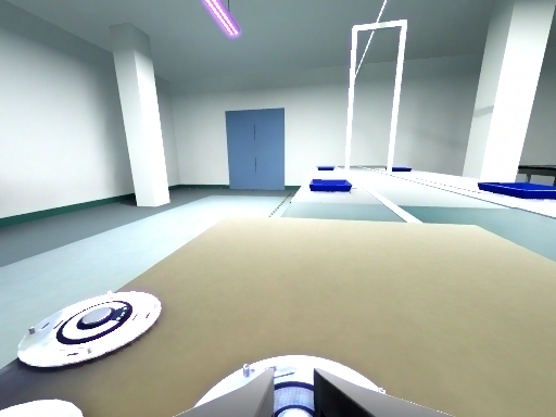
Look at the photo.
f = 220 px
### What's the approach distance from the fingertips to the white disc at x=78, y=340 (cm)? Number only.
6.8

### For alignment with the white disc at x=78, y=340, what lateral step should the arm take (cm)?
left 14.5

